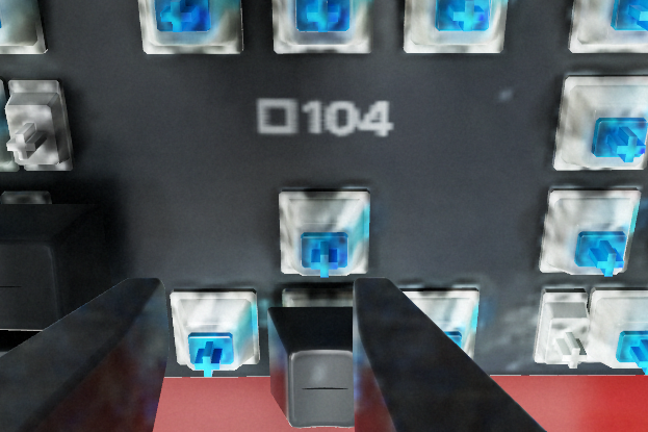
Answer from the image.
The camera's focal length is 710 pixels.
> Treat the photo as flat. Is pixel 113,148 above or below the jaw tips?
above
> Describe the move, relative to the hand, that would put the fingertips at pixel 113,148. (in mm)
26mm left; 11mm up; 30mm forward
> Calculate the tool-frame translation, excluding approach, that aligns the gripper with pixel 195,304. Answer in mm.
15mm left; 18mm down
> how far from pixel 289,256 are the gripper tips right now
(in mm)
about 30mm
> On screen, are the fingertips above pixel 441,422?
yes
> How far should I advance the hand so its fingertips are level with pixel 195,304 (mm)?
about 30mm
